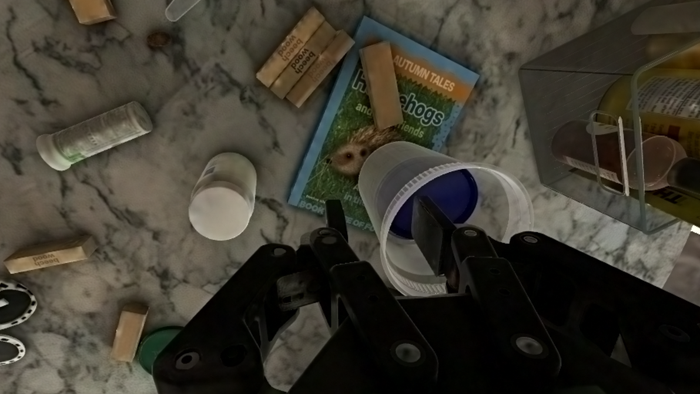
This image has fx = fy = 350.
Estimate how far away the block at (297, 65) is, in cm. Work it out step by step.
Real size ≈ 7.5 cm
Endpoints: (274, 94), (331, 25)
Apparent size = √((331 - 274)² + (94 - 25)²) = 89 px
Distance from the camera = focal length · real size / apparent size = 350 · 7.5 / 89 = 29.5 cm
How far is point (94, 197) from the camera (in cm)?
35.3
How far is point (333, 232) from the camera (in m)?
0.126
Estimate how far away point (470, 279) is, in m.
0.099
